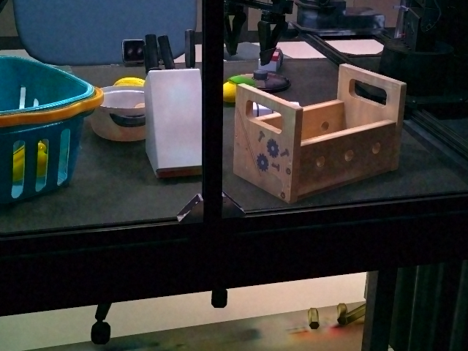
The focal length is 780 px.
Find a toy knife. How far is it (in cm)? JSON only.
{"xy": [189, 53], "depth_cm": 107.1}
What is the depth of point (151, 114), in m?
1.05
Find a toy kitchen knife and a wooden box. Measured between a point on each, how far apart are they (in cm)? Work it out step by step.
Toy kitchen knife: at (170, 63), depth ≈ 106.5 cm
Wooden box: at (324, 145), depth ≈ 100.4 cm
Gap across the image ≈ 23.6 cm
Depth gap = 106.5 − 100.4 = 6.1 cm
Straight-line distance = √(gap across the image² + depth gap²) = √(23.6² + 6.1²) = 24.4 cm
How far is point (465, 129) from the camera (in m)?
1.30
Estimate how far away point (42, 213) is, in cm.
94.2
